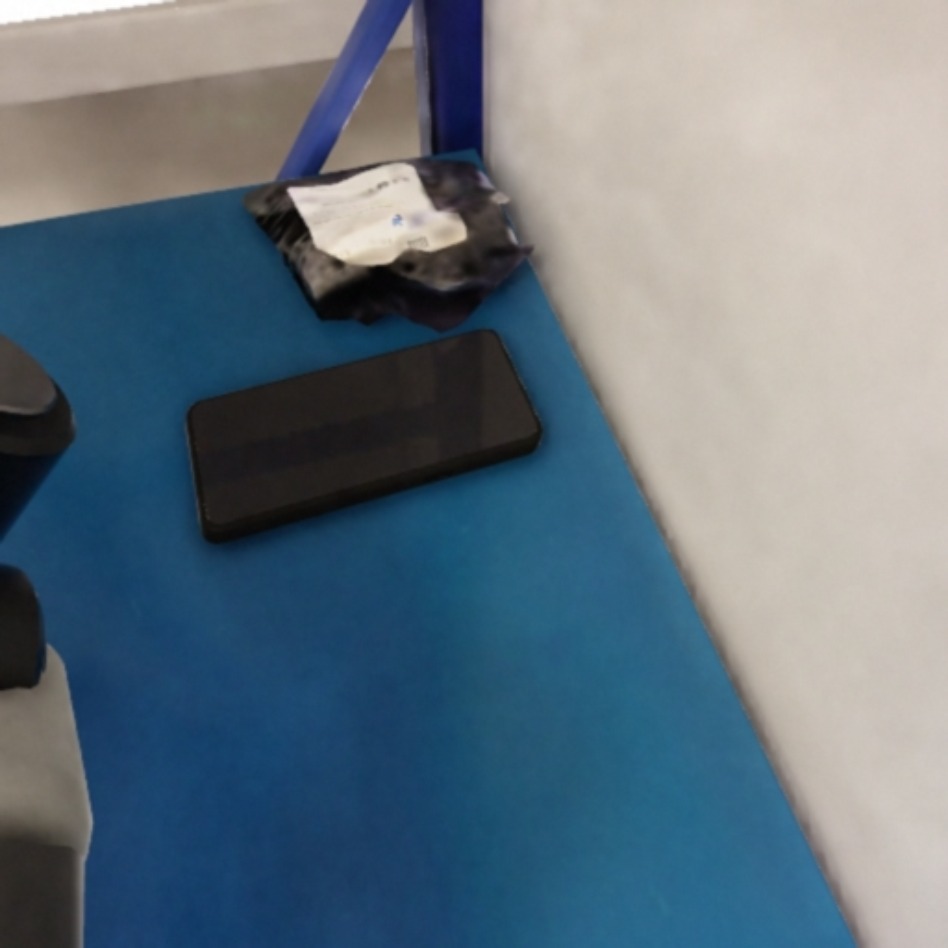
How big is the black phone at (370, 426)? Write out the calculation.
True size ≈ 16.6 cm
Opposite edges: (192, 477), (521, 383)
Size in the image = √((521 - 192)² + (477 - 383)²) = 342 px
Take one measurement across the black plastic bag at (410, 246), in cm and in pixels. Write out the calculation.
True size ≈ 12.7 cm
Opposite edges: (291, 270), (510, 228)
Size in the image = √((510 - 291)² + (270 - 228)²) = 223 px
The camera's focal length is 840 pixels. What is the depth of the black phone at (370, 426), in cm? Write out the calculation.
Distance from the camera = focal length × true size / size in the image = 840 × 16.6 / 342 = 40.8 cm
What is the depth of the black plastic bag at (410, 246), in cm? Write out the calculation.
Distance from the camera = focal length × true size / size in the image = 840 × 12.7 / 223 = 47.8 cm
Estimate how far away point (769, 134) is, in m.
0.24
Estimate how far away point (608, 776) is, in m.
0.32
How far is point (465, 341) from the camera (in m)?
0.44
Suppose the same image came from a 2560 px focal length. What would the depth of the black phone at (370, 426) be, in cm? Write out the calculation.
Distance from the camera = focal length × true size / size in the image = 2560 × 16.6 / 342 = 124.3 cm
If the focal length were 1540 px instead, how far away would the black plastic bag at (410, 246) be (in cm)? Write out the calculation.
Distance from the camera = focal length × true size / size in the image = 1540 × 12.7 / 223 = 87.7 cm
